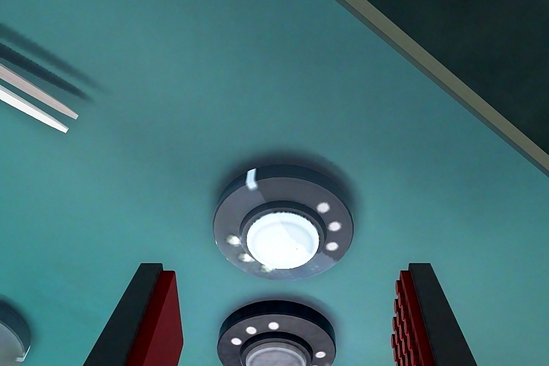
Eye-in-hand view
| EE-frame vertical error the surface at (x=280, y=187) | 2.0 cm up. |
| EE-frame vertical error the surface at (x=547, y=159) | 1.4 cm up. |
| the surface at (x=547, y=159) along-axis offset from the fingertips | 4.7 cm. |
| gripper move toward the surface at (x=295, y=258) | 0.2 cm right; 0.1 cm up; 1.7 cm forward. |
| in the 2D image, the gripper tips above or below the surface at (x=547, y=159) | Below. |
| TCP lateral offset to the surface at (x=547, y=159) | 7.5 cm right. |
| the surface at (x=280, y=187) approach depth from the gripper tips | 1.8 cm. |
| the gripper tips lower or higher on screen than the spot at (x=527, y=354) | Higher. |
